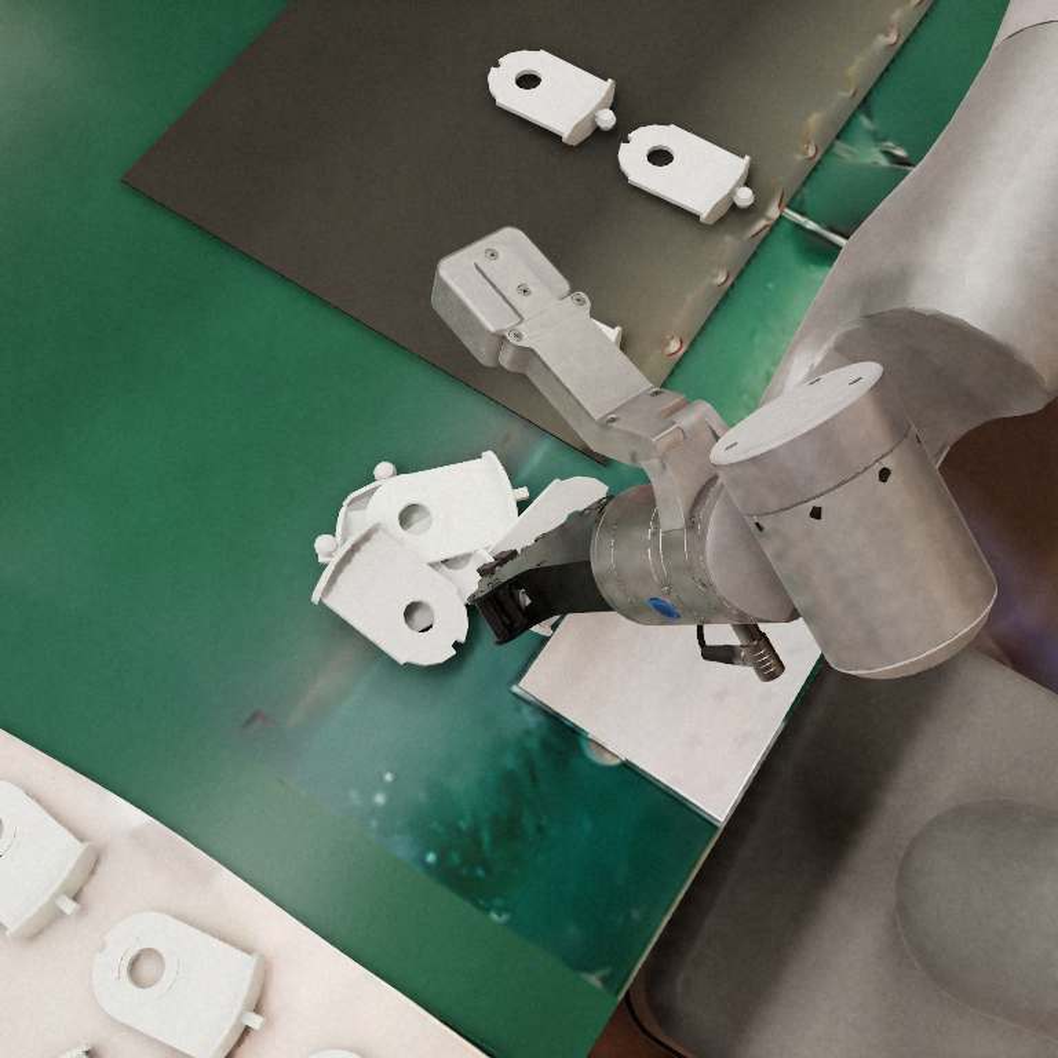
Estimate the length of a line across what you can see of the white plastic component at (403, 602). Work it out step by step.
Physical span ≈ 9.8 cm
Endpoints: (315, 540), (459, 641)
Apparent span = sqrt((459 - 315)^2 + (641 - 540)^2) = 176 px
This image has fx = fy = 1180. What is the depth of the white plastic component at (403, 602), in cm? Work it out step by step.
Distance from the camera = focal length * physical span / apparent span = 1180 * 9.8 / 176 = 65.7 cm
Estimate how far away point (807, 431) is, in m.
0.334
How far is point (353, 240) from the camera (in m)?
0.776
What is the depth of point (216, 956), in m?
0.604
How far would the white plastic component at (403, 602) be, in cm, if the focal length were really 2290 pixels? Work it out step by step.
Distance from the camera = focal length * physical span / apparent span = 2290 * 9.8 / 176 = 127.5 cm
